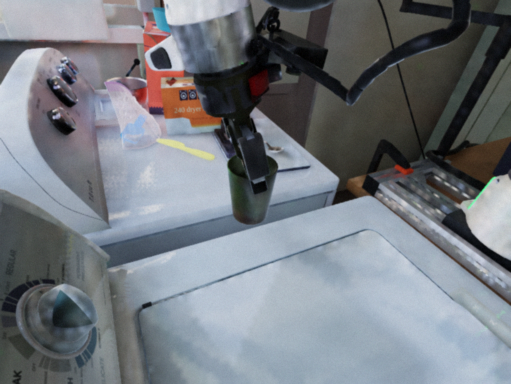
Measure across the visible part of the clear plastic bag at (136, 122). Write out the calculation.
Physical size ≈ 14.7 cm
Endpoints: (127, 88), (144, 147)
Size in pixels = √((144 - 127)² + (147 - 88)²) = 61 px
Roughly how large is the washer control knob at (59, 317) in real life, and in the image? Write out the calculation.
Physical size ≈ 5.9 cm
Endpoints: (28, 298), (88, 334)
Size in pixels = √((88 - 28)² + (334 - 298)²) = 70 px
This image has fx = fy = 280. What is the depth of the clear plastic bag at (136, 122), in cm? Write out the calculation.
Distance = focal length × physical size / size in pixels = 280 × 14.7 / 61 = 67.5 cm
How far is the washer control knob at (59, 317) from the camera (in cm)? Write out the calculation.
Distance = focal length × physical size / size in pixels = 280 × 5.9 / 70 = 23.6 cm
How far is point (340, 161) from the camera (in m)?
2.033
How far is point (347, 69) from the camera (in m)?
1.586
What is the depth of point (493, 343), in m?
0.390
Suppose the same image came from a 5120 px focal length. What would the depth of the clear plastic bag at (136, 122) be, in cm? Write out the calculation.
Distance = focal length × physical size / size in pixels = 5120 × 14.7 / 61 = 1233.8 cm
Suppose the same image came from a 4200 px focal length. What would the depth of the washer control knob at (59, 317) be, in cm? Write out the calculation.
Distance = focal length × physical size / size in pixels = 4200 × 5.9 / 70 = 354.0 cm
